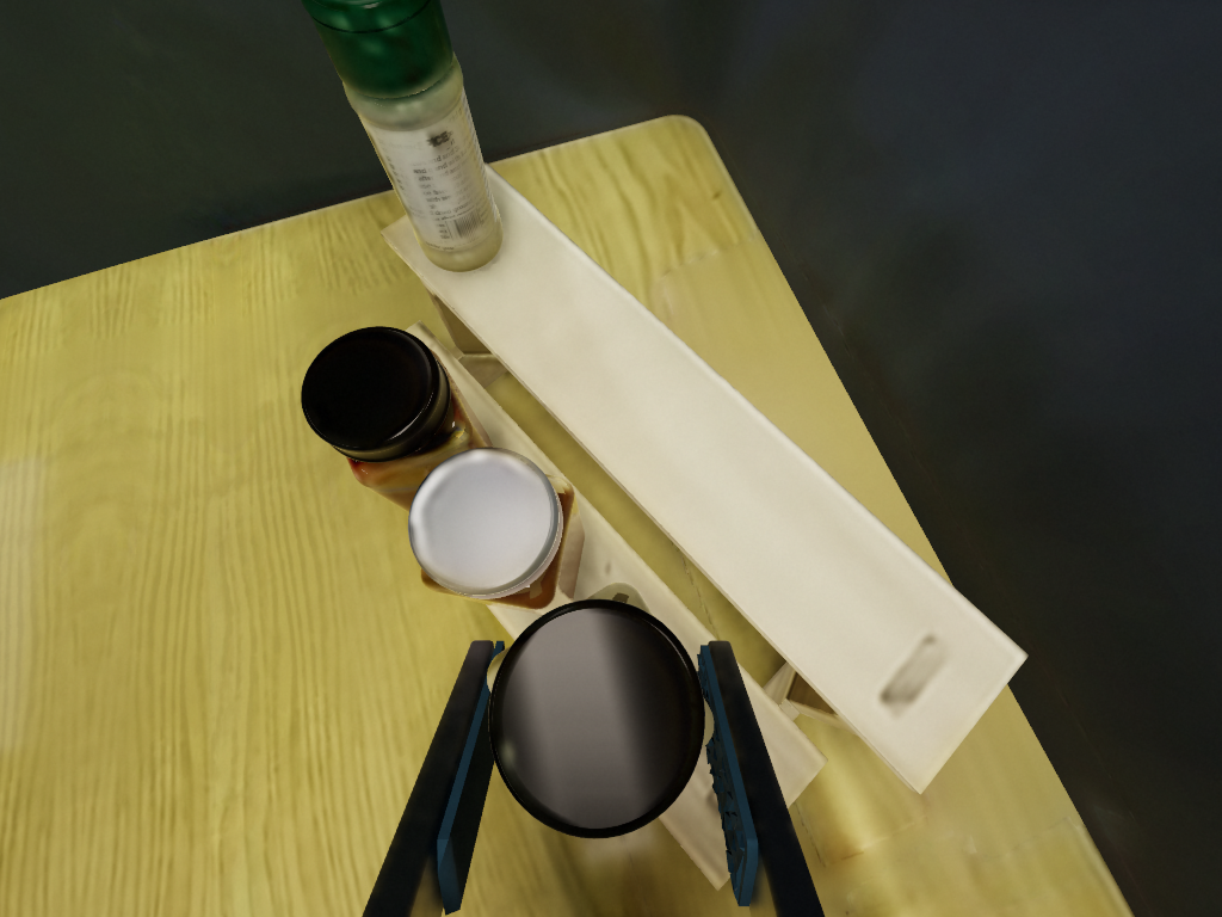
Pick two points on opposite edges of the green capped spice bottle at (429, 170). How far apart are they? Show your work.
Actual size ≈ 3.3 cm
Edge pixels: (390, 181), (481, 156)
Size in the image = √((481 - 390)² + (181 - 156)²) = 94 px
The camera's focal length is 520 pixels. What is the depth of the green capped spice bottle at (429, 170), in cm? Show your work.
Depth = focal length × actual size / size in the image = 520 × 3.3 / 94 = 18.3 cm
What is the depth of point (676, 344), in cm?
21.1
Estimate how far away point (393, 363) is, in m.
0.162
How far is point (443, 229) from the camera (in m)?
0.197
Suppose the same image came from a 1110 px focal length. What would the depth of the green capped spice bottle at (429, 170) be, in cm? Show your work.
Depth = focal length × actual size / size in the image = 1110 × 3.3 / 94 = 39.0 cm
